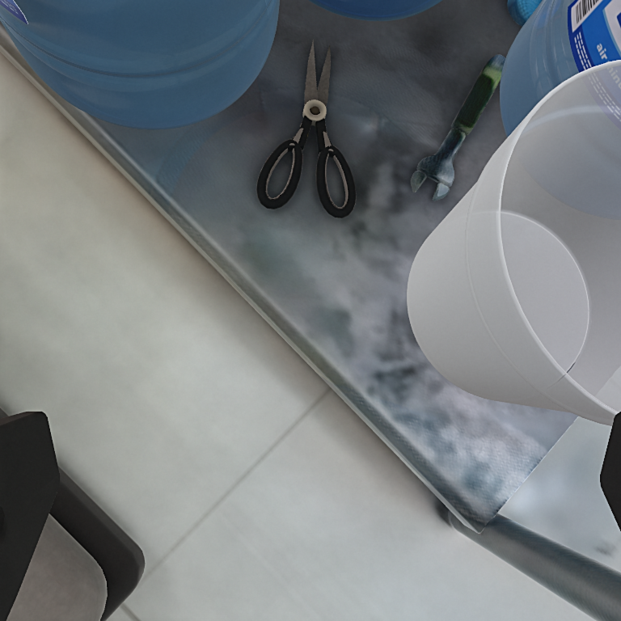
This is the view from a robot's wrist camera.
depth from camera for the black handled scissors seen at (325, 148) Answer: 0.551 meters
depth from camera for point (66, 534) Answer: 0.427 meters
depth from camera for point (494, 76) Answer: 0.587 meters
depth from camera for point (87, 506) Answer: 0.485 meters
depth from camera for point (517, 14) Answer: 0.612 meters
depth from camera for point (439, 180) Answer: 0.565 meters
